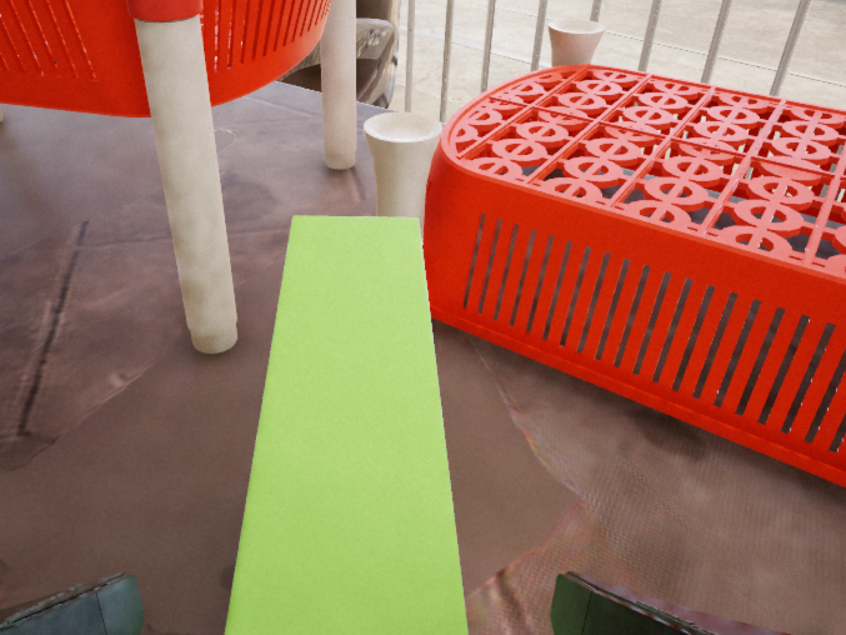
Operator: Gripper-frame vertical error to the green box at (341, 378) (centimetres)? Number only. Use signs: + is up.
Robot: +1.2
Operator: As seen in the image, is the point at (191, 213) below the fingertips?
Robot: no
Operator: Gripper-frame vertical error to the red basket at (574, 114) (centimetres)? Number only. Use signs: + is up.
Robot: +2.0
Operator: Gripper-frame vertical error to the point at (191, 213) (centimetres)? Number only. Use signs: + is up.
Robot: +0.6
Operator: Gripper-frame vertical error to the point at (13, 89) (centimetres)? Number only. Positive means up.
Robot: +4.5
